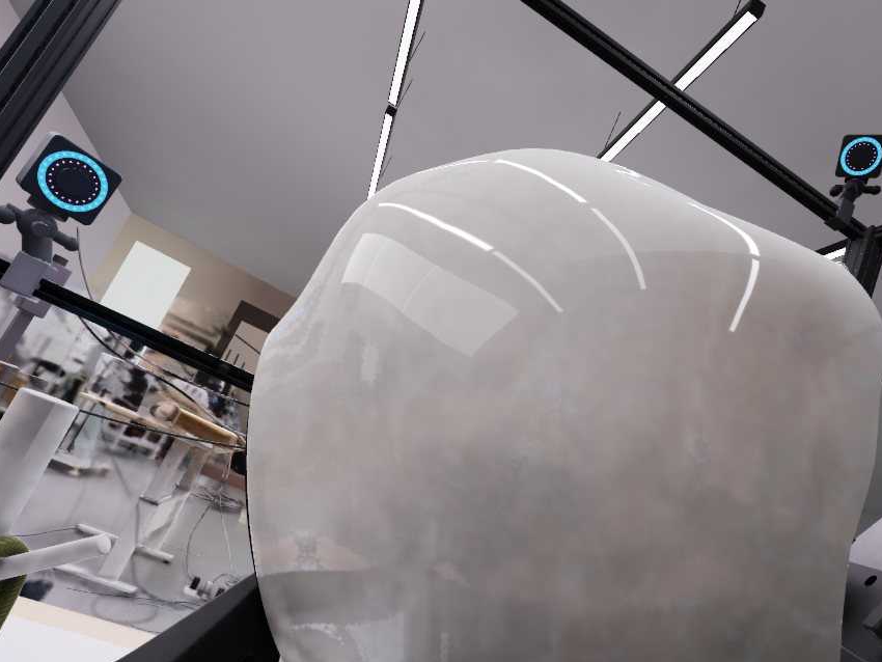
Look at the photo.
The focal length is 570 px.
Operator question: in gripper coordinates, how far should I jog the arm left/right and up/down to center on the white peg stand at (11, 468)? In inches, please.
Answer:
left 6.9 inches, down 1.3 inches
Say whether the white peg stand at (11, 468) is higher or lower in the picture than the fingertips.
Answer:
higher
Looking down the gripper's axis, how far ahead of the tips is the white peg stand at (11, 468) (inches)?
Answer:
3.7 inches
